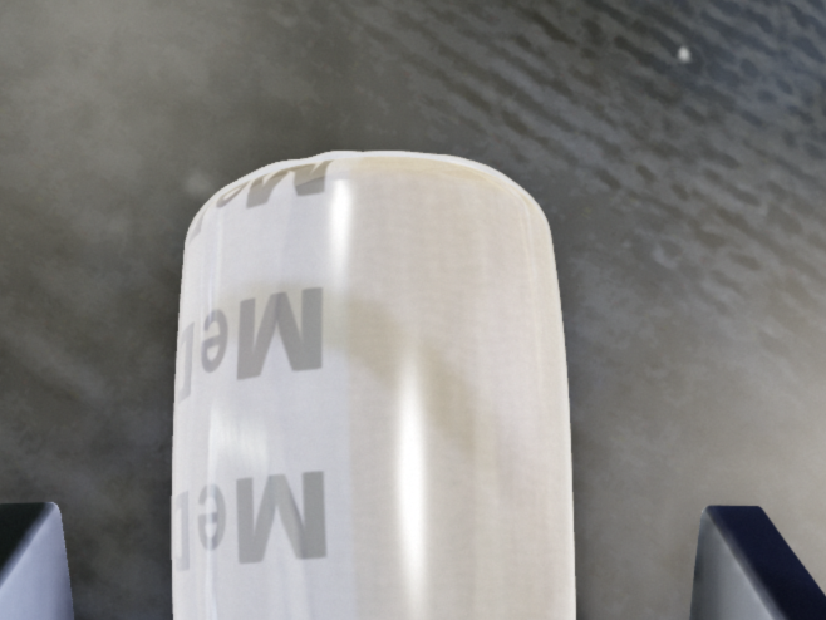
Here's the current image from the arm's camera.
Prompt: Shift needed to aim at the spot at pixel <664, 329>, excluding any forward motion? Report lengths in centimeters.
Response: It needs 4.5 centimetres right and 1.8 centimetres up.

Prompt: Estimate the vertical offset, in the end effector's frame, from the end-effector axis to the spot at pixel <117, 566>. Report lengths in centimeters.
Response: Move 1.4 centimetres down.

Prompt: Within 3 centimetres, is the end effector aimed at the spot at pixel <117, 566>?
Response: no

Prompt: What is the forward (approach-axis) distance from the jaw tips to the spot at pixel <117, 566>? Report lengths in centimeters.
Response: 1.8 centimetres more.

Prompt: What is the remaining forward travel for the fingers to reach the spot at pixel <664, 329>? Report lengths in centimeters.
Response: Roughly 3.7 centimetres.

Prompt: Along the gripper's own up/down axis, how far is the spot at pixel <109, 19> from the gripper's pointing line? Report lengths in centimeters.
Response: Go 6.4 centimetres up.

